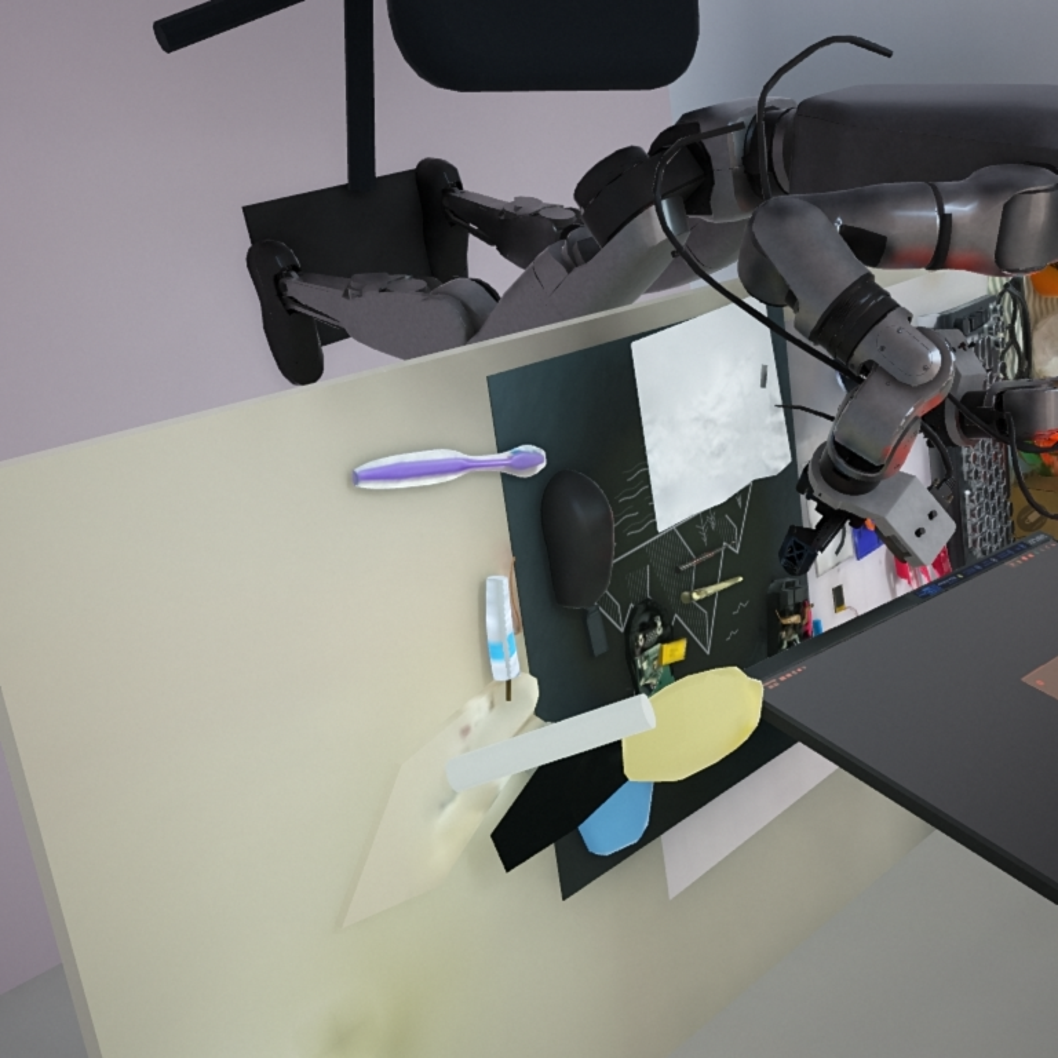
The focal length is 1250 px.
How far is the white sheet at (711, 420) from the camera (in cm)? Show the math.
True size ≈ 18.5 cm
Endpoints: (695, 318), (725, 500)
Apparent size = √((725 - 695)² + (500 - 318)²) = 184 px
Distance = focal length · true size / apparent size = 1250 · 18.5 / 184 = 125.7 cm
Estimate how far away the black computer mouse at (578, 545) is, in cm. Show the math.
True size ≈ 11.9 cm
Endpoints: (578, 472), (578, 608)
Apparent size = 608 - 472 = 136 px
Distance = focal length · true size / apparent size = 1250 · 11.9 / 136 = 109.4 cm
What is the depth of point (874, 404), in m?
0.90
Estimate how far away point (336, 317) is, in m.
1.62
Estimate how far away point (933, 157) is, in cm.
105.5
